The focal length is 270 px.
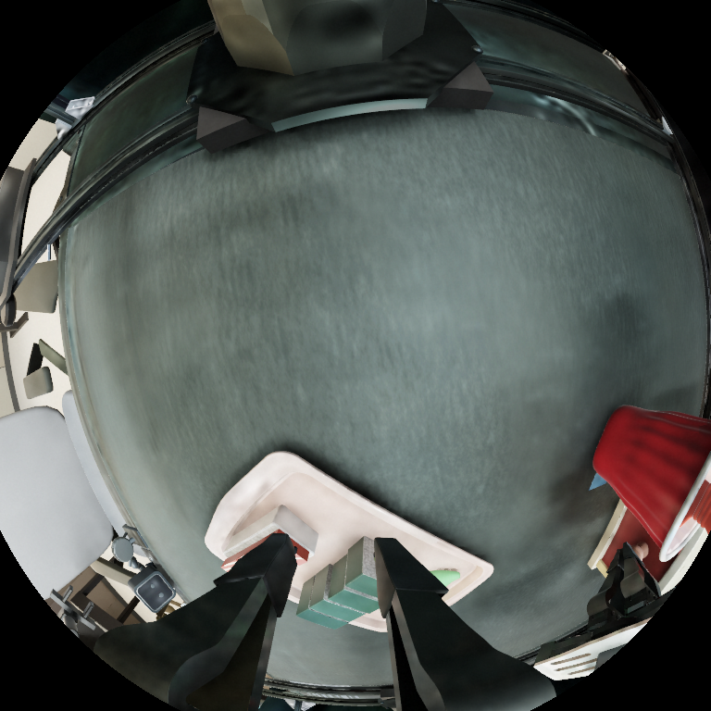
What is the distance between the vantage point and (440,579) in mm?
161

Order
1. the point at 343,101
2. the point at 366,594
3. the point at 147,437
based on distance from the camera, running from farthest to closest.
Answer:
1. the point at 147,437
2. the point at 366,594
3. the point at 343,101

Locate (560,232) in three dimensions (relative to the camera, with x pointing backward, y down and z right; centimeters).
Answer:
(-13.4, -8.3, 13.8)

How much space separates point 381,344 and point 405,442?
62mm

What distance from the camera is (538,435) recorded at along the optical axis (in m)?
0.154

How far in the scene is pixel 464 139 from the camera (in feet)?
0.423

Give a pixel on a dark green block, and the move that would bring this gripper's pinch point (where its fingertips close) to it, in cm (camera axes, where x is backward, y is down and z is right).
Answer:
[307,611], offset (-5.5, 12.3, -2.9)

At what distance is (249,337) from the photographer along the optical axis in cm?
15.4

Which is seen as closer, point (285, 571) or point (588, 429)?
point (285, 571)

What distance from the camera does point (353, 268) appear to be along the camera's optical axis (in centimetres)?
14.6

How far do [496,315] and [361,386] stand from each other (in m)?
0.090

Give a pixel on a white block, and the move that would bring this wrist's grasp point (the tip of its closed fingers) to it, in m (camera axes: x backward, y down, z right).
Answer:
[286, 521], offset (-0.069, 0.038, -0.038)

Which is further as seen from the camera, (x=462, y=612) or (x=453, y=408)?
(x=462, y=612)

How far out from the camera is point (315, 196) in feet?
0.461

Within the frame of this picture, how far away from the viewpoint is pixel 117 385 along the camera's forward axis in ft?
0.541

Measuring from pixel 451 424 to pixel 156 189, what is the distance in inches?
10.61

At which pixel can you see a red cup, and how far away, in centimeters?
(641, 467), 9.4 centimeters

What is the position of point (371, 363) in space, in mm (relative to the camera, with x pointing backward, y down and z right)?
(-152, 4, 9)

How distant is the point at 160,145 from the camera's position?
5.19 inches

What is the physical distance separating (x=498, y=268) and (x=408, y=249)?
0.056 metres
